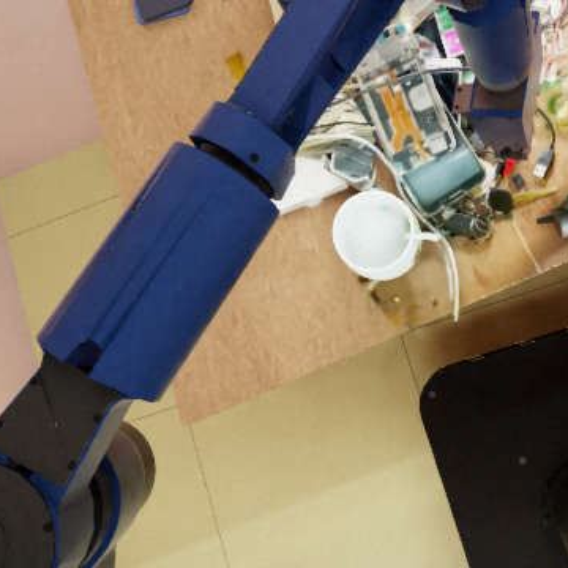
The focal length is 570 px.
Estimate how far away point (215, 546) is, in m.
1.448
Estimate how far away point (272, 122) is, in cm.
26.0
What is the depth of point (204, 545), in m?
1.453
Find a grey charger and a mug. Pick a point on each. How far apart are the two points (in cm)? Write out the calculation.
Grey charger: at (349, 164), depth ≈ 65.2 cm
Mug: at (368, 245), depth ≈ 67.2 cm
Difference across the image ≈ 9.3 cm
Depth difference = 67.2 - 65.2 = 2.0 cm
Total distance = √(difference across the image² + depth difference²) = √(9.3² + 2.0²) = 9.5 cm
